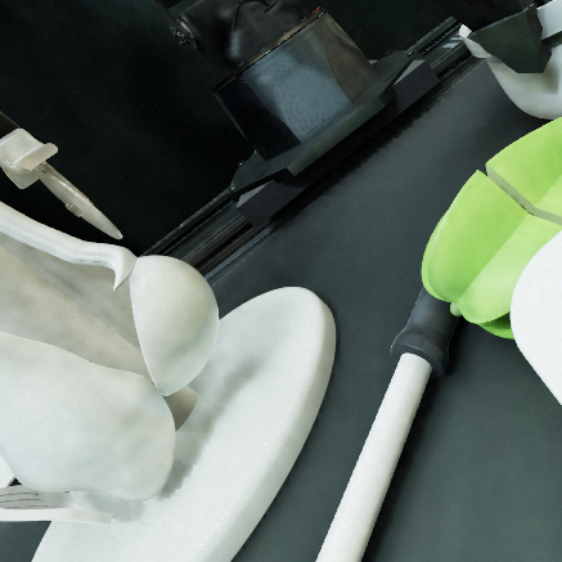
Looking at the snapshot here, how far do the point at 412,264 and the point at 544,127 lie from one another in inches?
3.67

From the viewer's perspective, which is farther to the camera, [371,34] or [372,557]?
[371,34]

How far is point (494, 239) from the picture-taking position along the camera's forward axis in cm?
10.8

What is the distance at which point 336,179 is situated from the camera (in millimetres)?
365

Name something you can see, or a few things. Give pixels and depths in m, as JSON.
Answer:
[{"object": "toy serving spoon", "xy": [23, 401], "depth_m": 0.167}]

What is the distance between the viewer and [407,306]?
0.17 meters

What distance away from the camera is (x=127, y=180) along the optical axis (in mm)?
608

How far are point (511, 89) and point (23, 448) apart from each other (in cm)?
21.3

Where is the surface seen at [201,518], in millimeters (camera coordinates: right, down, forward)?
(-16, 62, 167)

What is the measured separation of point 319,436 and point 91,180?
0.52 metres

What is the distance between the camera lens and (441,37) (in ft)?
1.53

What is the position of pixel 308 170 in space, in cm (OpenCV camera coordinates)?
(2.3, -8.7, 34.2)

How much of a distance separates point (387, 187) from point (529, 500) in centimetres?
20.2

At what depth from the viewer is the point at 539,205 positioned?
0.10 meters

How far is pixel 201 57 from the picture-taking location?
554 mm

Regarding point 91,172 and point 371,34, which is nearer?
point 371,34

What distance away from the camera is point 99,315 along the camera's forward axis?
239 millimetres
